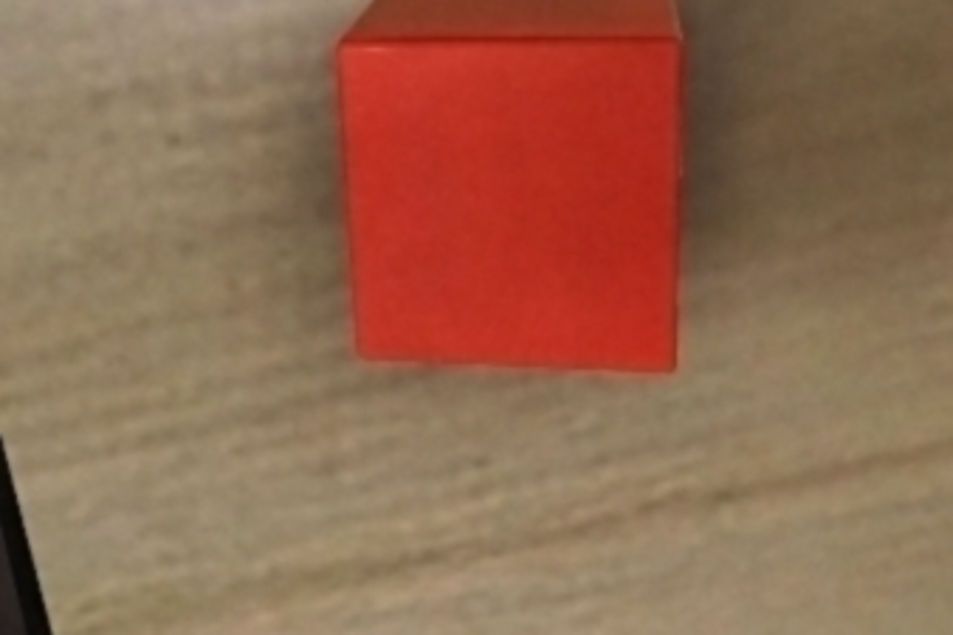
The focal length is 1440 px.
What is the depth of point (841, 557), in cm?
17.6
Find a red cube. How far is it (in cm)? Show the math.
Location: (539, 218)
Endpoints: (344, 177), (678, 177)
Apparent size = 678 - 344 = 334 px
True size ≈ 2.8 cm
Depth = focal length * true size / apparent size = 1440 * 2.8 / 334 = 12.1 cm
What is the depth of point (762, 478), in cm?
17.1
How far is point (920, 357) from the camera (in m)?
0.163
